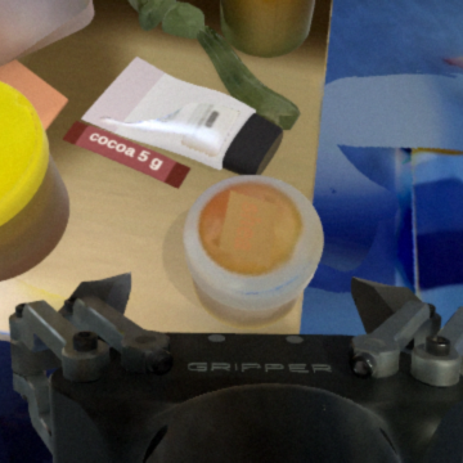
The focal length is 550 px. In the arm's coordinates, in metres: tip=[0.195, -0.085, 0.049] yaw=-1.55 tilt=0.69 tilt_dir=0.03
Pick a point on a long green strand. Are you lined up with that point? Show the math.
Long green strand: at (248, 85)
Where the gripper would land if lowered straight down: (238, 290)
Error right in the picture ≈ 0.010 m
Error up in the picture ≈ 0.169 m
Picture right, in the arm's axes = (cos(yaw), sin(yaw)) = (cos(-1.55), sin(-1.55)) = (0.021, -1.000)
Picture up, in the arm's axes = (-sin(yaw), cos(yaw)) = (1.000, 0.021)
Move = error right · picture right + error up · picture up = 0.010 · (0.021, -1.000) + 0.169 · (1.000, 0.021) = (0.169, -0.006) m
Goal = tip + move = (0.195, -0.085) + (0.169, -0.006) = (0.364, -0.091) m
Length of the move = √(0.169² + (-0.006)²) = 0.169 m
Lined up (within 0.02 m)? 0.169 ≥ 0.02, so no
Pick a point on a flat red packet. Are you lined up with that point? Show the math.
Flat red packet: at (136, 160)
Where the gripper would land if lowered straight down: (238, 290)
Error right in the picture ≈ -0.062 m
Error up in the picture ≈ 0.107 m
Picture right, in the arm's axes = (cos(yaw), sin(yaw)) = (cos(-1.55), sin(-1.55)) = (0.021, -1.000)
Picture up, in the arm's axes = (-sin(yaw), cos(yaw)) = (1.000, 0.021)
Move = error right · picture right + error up · picture up = -0.062 · (0.021, -1.000) + 0.107 · (1.000, 0.021) = (0.106, 0.064) m
Goal = tip + move = (0.195, -0.085) + (0.106, 0.064) = (0.301, -0.021) m
Length of the move = √(0.106² + 0.064²) = 0.124 m
Lined up (within 0.02 m)? 0.124 ≥ 0.02, so no
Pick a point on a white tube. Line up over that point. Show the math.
White tube: at (163, 99)
Where the gripper would land if lowered straight down: (238, 290)
Error right in the picture ≈ -0.048 m
Error up in the picture ≈ 0.157 m
Picture right, in the arm's axes = (cos(yaw), sin(yaw)) = (cos(-1.55), sin(-1.55)) = (0.021, -1.000)
Picture up, in the arm's axes = (-sin(yaw), cos(yaw)) = (1.000, 0.021)
Move = error right · picture right + error up · picture up = -0.048 · (0.021, -1.000) + 0.157 · (1.000, 0.021) = (0.156, 0.051) m
Goal = tip + move = (0.195, -0.085) + (0.156, 0.051) = (0.351, -0.034) m
Length of the move = √(0.156² + 0.051²) = 0.164 m
Lined up before moving (within 0.02 m)? 0.164 ≥ 0.02, so no
